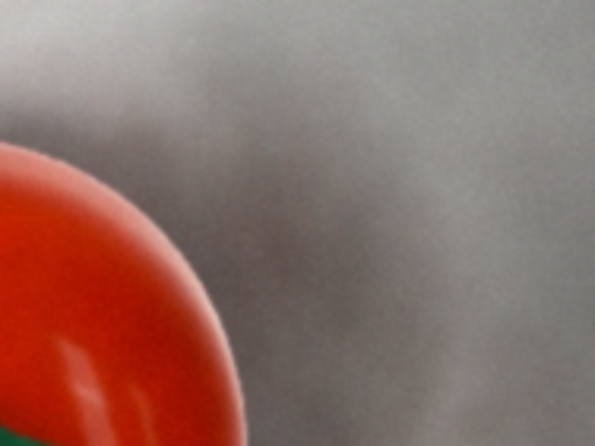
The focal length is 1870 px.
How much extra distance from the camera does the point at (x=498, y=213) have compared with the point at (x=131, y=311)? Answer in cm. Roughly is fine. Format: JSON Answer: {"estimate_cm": 4}
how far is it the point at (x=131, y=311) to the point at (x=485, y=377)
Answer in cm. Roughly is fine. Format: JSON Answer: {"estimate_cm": 6}
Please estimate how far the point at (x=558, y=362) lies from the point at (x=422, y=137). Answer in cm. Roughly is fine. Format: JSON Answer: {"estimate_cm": 3}
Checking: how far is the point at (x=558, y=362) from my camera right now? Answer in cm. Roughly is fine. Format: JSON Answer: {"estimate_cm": 21}
